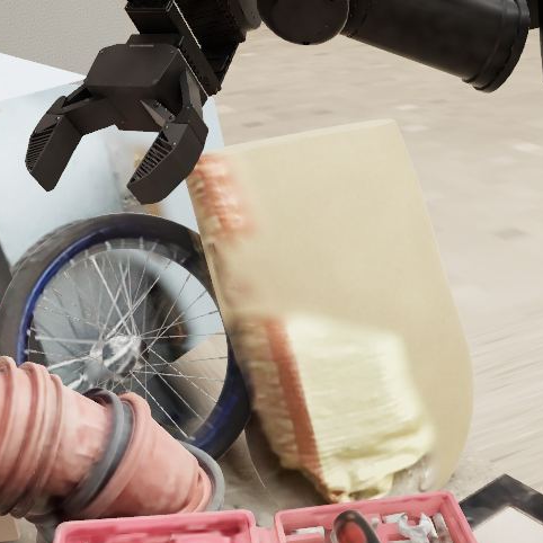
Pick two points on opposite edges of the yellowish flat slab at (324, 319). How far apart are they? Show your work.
True span: about 40.7 cm
Edge pixels: (231, 341), (451, 290)
Apparent span = sqrt((451 - 231)^2 + (341 - 290)^2) = 226 px
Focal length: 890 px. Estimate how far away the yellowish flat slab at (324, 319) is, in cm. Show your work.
Depth = focal length * true span / apparent span = 890 * 40.7 / 226 = 160.3 cm
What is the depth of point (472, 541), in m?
0.544
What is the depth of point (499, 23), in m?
0.763
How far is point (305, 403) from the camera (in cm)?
149.5
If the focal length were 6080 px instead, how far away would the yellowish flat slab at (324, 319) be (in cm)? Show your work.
Depth = focal length * true span / apparent span = 6080 * 40.7 / 226 = 1094.9 cm
